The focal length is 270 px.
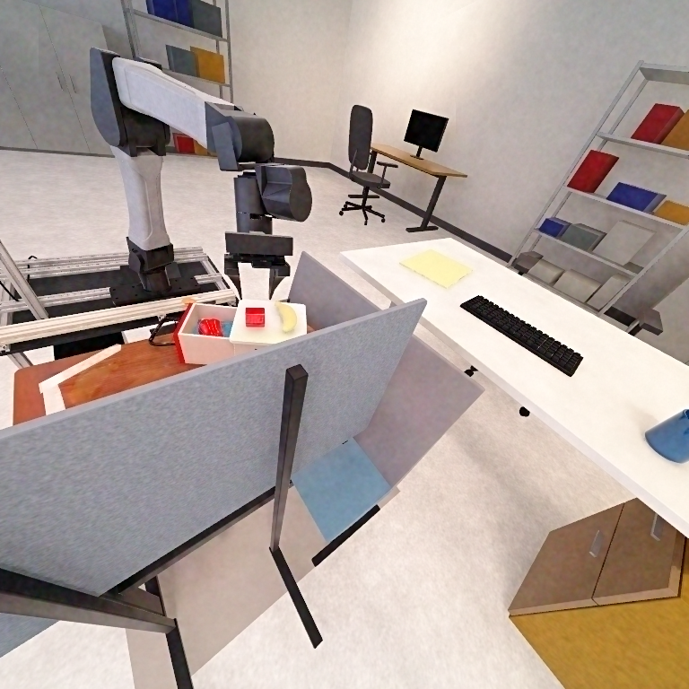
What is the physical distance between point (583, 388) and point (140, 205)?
44.37 inches

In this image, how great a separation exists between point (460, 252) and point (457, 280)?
13.86 inches

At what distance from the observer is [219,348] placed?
58.2cm

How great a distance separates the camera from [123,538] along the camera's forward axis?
0.347 m

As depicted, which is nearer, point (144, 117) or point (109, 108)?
point (109, 108)

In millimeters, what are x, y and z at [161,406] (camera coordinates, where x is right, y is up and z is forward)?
(-166, -56, 247)

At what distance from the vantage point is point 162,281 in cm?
70.4

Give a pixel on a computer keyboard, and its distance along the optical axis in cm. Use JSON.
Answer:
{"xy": [520, 333], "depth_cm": 82.9}

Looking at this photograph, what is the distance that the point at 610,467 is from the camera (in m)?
0.563

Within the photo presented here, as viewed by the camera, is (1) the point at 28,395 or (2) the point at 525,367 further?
(2) the point at 525,367

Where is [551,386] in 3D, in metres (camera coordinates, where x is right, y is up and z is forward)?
(0.531, -0.107, 0.702)

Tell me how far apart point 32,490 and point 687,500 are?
984mm

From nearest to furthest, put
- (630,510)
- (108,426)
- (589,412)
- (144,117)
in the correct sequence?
(108,426), (144,117), (589,412), (630,510)

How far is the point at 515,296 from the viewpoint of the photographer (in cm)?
106.7

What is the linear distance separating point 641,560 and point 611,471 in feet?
1.042

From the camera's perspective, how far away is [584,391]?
714 mm

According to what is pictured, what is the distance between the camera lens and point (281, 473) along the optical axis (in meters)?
0.489

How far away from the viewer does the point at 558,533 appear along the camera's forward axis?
3.485ft
